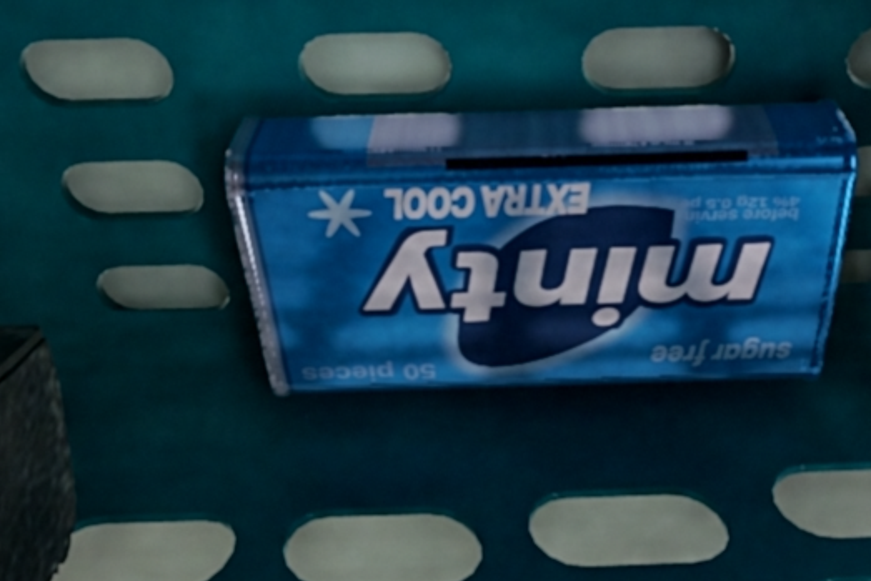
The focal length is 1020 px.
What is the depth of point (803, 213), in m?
0.130
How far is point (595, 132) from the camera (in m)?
0.129
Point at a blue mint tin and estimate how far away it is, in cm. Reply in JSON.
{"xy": [528, 280], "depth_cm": 13.5}
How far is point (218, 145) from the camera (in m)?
0.141
